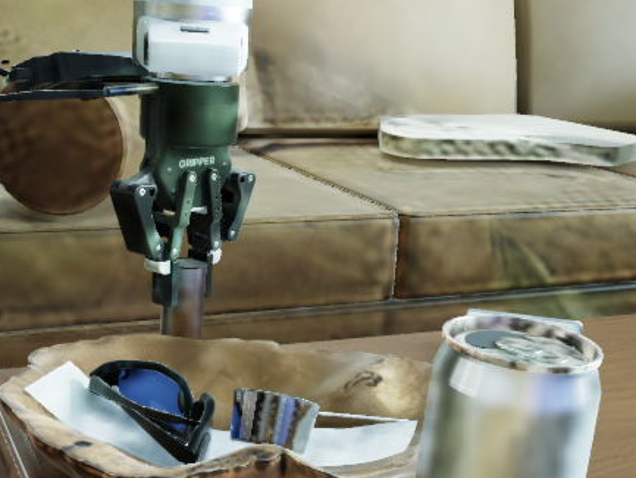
(1) Can you tell me which is farther away, the black sunglasses seen at 140,397 or the spot at 407,77?
Solution: The spot at 407,77
(2) Distance from camera to the spot at 80,0: does it exceed 4 m? (Y/N)
Solution: N
(3) Let me know the depth of the silver can seen at 545,394.
Solution: Approx. 0.33 m
(4) Please report the distance between the lens and the spot at 523,128.
Solution: Approx. 1.93 m
(5) What depth would a depth sensor at the camera report for the spot at 365,355?
Solution: Approx. 0.77 m
